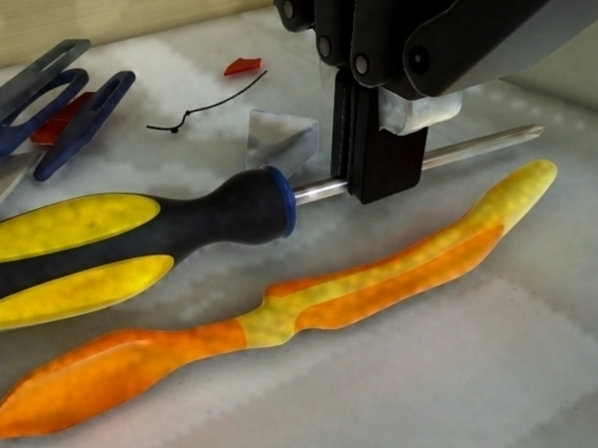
Say the depth of the spot at (555, 352).
Answer:
0.124 meters
Could you figure out which of the spot at (478, 205) and the spot at (37, 169) is farther away?
Answer:
the spot at (37, 169)
As seen in the photo, which lies farther from the camera: the spot at (306, 431) or the clear wedge-shaped block at (268, 144)?
Answer:
the clear wedge-shaped block at (268, 144)
Distance of the spot at (296, 383) from the lens?
Answer:
0.113 meters
please estimate depth for the spot at (486, 297)
Answer:
0.137 meters
Please report the distance between the lens and the spot at (17, 131).
Answer:
0.182 meters
